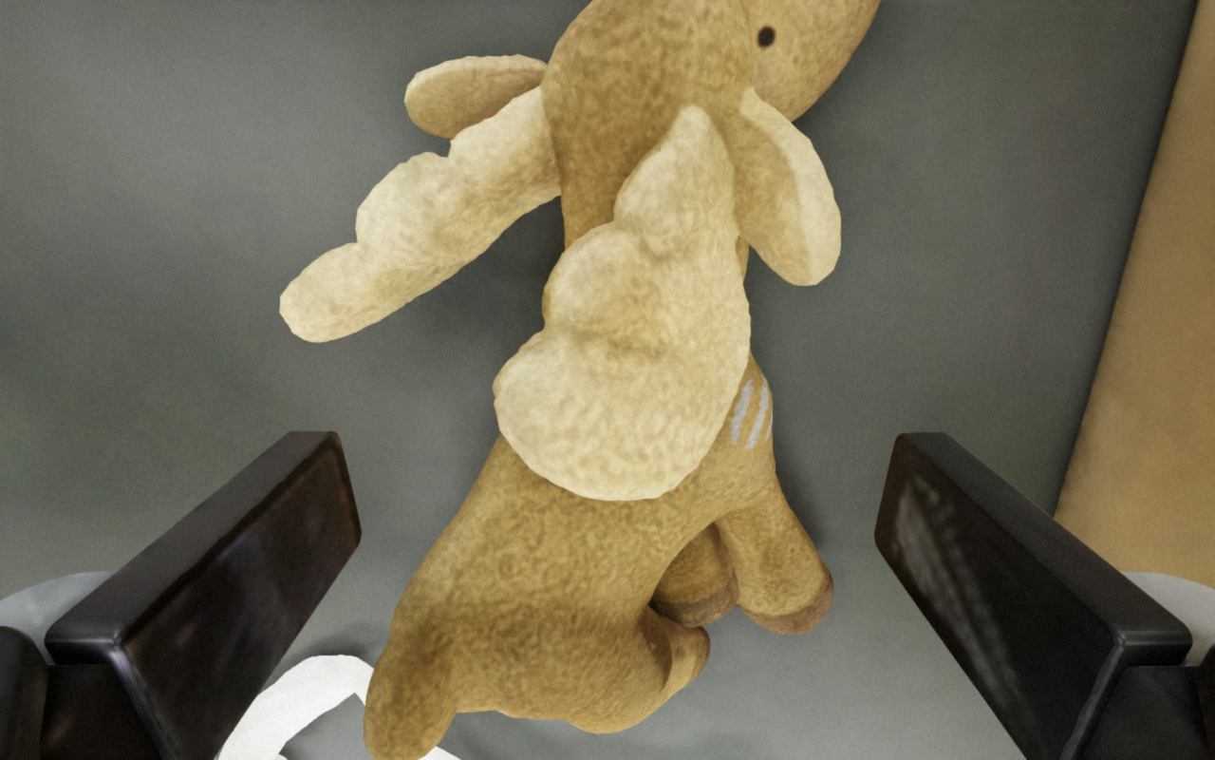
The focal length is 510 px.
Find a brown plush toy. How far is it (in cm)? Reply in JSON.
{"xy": [651, 119], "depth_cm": 8.0}
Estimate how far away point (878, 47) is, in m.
0.124
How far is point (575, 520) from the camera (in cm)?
10.7
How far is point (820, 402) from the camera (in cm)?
16.0
